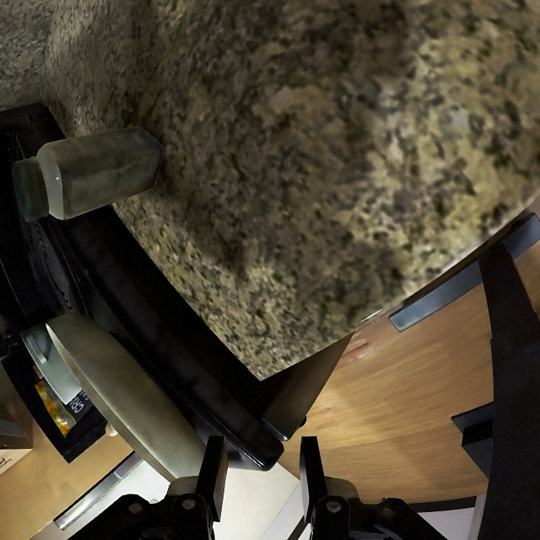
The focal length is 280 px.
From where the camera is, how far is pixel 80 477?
3.266 ft

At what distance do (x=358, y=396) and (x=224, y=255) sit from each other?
4.837 feet

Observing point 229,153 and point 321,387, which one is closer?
point 229,153

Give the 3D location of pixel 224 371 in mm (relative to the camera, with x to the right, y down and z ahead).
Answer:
(-45, 99, 259)

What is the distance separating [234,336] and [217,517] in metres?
0.181

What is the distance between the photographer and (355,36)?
0.099 metres

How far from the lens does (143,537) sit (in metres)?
0.061

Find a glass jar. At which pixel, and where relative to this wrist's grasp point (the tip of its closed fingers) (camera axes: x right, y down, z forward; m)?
(121, 167), offset (-0.104, -0.161, 0.057)

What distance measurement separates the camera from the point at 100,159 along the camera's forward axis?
156mm

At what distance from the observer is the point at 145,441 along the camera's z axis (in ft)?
0.574

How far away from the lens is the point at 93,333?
217 mm

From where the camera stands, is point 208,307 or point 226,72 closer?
point 226,72

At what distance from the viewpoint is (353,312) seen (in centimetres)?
17.2

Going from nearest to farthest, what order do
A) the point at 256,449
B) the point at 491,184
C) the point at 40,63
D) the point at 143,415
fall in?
1. the point at 491,184
2. the point at 143,415
3. the point at 256,449
4. the point at 40,63

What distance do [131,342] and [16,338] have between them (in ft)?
2.362

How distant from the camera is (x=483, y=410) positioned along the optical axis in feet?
2.109

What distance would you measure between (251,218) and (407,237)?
0.100m

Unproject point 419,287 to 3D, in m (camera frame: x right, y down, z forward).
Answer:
(0.084, 0.010, 0.141)

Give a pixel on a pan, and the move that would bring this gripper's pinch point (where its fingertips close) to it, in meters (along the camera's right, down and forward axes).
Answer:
(132, 419), offset (-0.103, 0.029, 0.061)
